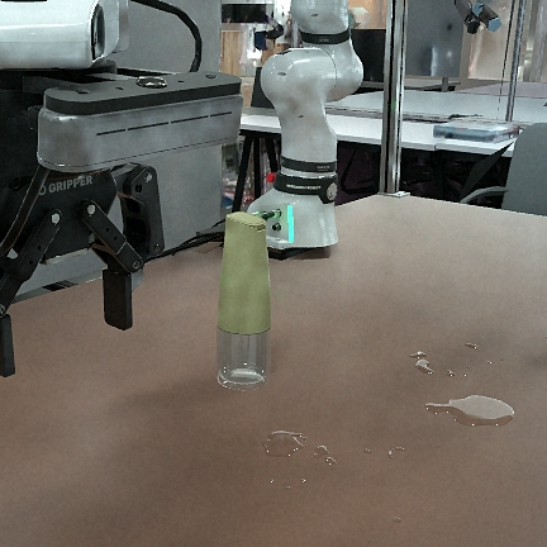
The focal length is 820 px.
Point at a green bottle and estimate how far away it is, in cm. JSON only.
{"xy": [243, 333], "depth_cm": 106.5}
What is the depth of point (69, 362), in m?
1.179
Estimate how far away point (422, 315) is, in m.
1.363
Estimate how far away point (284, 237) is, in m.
1.679
